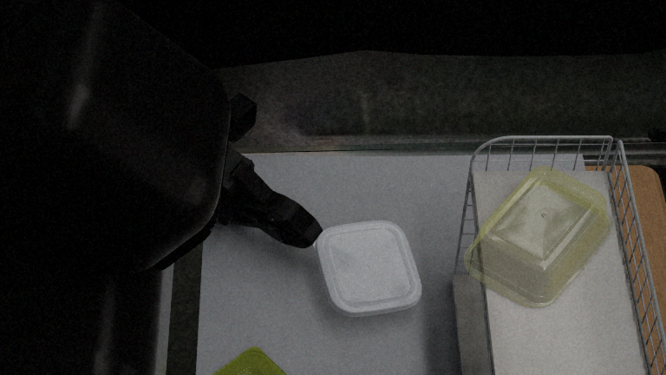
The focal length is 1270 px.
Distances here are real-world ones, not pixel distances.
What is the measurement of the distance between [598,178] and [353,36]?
42.72 inches

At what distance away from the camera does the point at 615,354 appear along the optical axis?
1.239m

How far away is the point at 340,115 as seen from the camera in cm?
263.0

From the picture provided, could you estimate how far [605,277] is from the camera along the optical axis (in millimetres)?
1301

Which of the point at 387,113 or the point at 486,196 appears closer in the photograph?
the point at 486,196

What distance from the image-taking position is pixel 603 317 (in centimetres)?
126.8

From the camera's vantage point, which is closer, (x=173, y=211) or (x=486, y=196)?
(x=173, y=211)

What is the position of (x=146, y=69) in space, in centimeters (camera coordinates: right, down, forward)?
(-11.9, -7.6, 81.0)

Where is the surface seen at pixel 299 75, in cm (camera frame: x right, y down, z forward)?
(-7.1, -23.8, 270.6)

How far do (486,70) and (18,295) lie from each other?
198.7cm

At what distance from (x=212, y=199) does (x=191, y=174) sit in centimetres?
2.6

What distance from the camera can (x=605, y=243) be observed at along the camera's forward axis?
52.39 inches

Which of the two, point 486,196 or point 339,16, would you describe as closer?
point 486,196

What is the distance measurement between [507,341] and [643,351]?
132 millimetres

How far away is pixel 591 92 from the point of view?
2683mm

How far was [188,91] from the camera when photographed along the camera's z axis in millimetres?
831

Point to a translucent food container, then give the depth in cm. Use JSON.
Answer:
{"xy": [570, 224], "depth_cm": 128.8}

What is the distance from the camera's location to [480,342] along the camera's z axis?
4.824 feet
